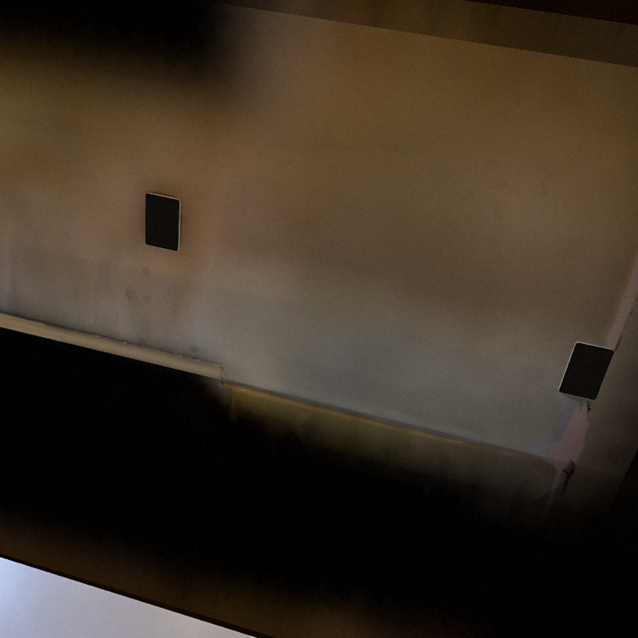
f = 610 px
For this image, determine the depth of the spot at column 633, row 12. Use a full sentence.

The spot at column 633, row 12 sits 0.98 meters from the camera.

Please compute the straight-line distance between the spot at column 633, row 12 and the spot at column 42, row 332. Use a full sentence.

Between the spot at column 633, row 12 and the spot at column 42, row 332, the distance is 1.41 meters.

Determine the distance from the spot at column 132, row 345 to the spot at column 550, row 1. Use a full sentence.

The spot at column 132, row 345 and the spot at column 550, row 1 are 1.13 meters apart.

